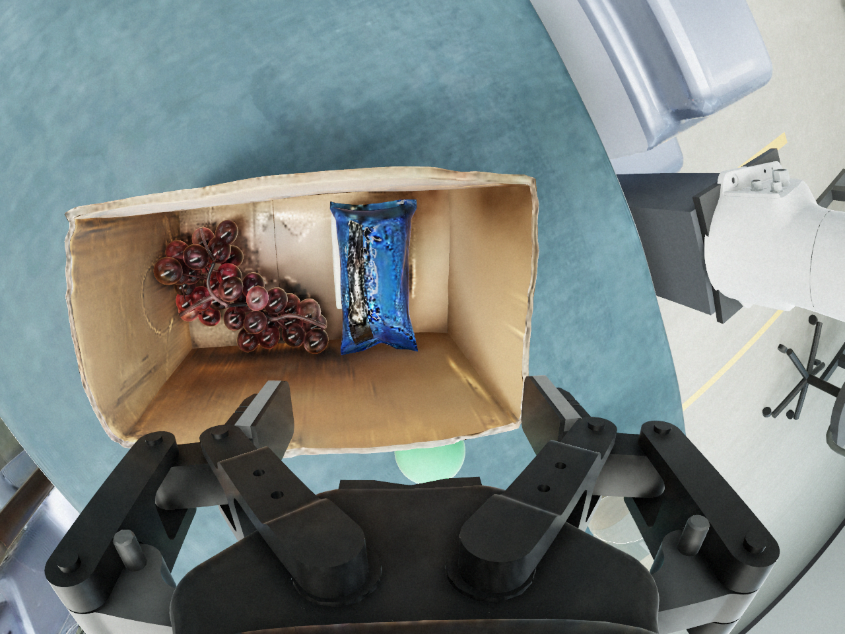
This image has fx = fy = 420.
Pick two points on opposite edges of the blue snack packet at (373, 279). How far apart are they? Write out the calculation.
True span ≈ 10.9 cm
Edge pixels: (372, 203), (375, 345)
Span in the image = √((375 − 372)² + (345 − 203)²) = 142 px
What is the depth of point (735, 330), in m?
1.46
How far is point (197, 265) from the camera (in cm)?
26.2
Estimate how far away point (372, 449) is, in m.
0.21
